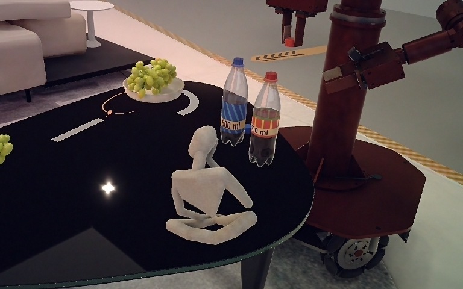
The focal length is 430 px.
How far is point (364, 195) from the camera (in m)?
1.234
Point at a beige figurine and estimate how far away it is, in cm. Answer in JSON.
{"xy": [204, 180], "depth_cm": 67.8}
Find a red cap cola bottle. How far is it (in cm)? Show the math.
Pixel: (264, 131)
Edge pixels: (260, 167), (271, 71)
Apparent size = sqrt((271 - 260)^2 + (167 - 71)^2) = 97 px
Real size ≈ 23.1 cm
Distance from the camera = focal length * real size / apparent size = 430 * 23.1 / 97 = 102.4 cm
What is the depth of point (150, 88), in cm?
131.1
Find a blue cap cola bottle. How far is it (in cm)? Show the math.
Pixel: (228, 127)
Edge pixels: (231, 143), (238, 57)
Apparent size = sqrt((238 - 231)^2 + (143 - 57)^2) = 86 px
Real size ≈ 22.2 cm
Distance from the camera = focal length * real size / apparent size = 430 * 22.2 / 86 = 111.0 cm
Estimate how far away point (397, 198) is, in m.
1.236
